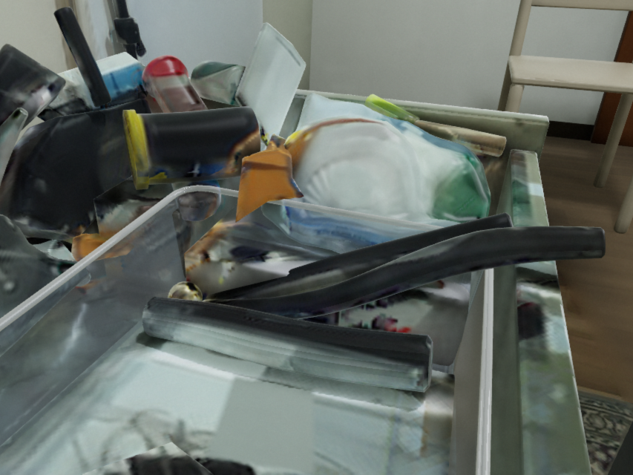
Looking at this photo, what's the depth of the point at (398, 194)?
27.3 cm

Looking at this photo, what's the depth of the point at (202, 367)?
22.2 cm

Looking at this photo, what's the depth of the black cylinder @ (170, 148)?
26.5 cm

Looking at this photo, what's the depth of the dark cylinder @ (308, 353)?
20.7 cm

Looking at this photo, what's the depth of the point at (499, 341)?
21.4 cm

Looking at this photo, what's the depth of the point at (123, 175)?
32.3 cm

In three-dimensional space, how far apart are the dark cylinder @ (308, 353) and the point at (123, 175)?
18.6 cm

